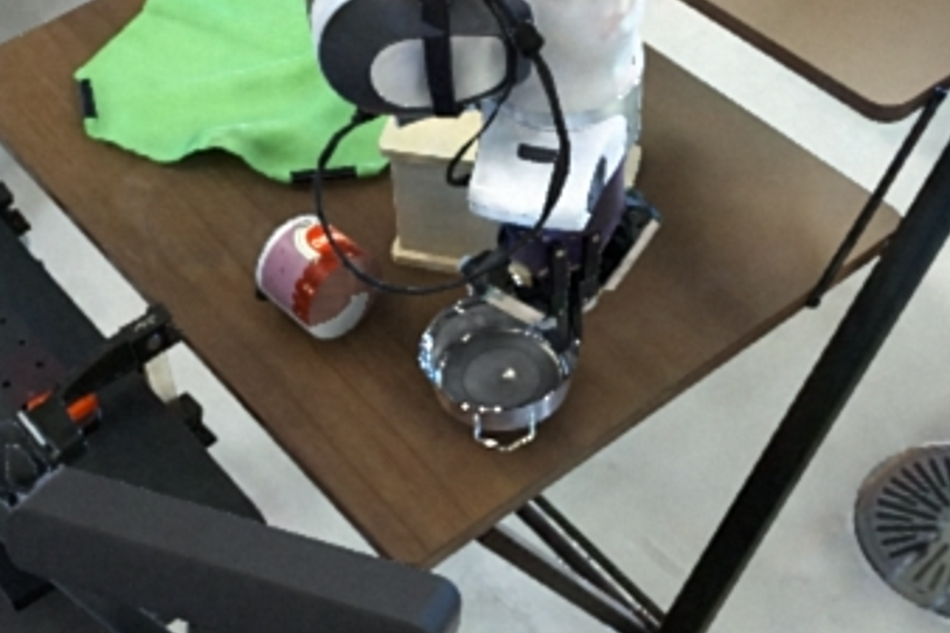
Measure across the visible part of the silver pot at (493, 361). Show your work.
Physical span ≈ 9.7 cm
Opposite edges: (422, 345), (564, 398)
Apparent span = √((564 − 422)² + (398 − 345)²) = 152 px
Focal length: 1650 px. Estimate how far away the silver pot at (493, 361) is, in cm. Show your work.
Distance = focal length × physical span / apparent span = 1650 × 9.7 / 152 = 105.3 cm
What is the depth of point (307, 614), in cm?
59.6
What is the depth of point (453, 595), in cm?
60.6
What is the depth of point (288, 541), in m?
0.62
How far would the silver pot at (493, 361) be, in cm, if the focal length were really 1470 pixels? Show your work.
Distance = focal length × physical span / apparent span = 1470 × 9.7 / 152 = 93.8 cm
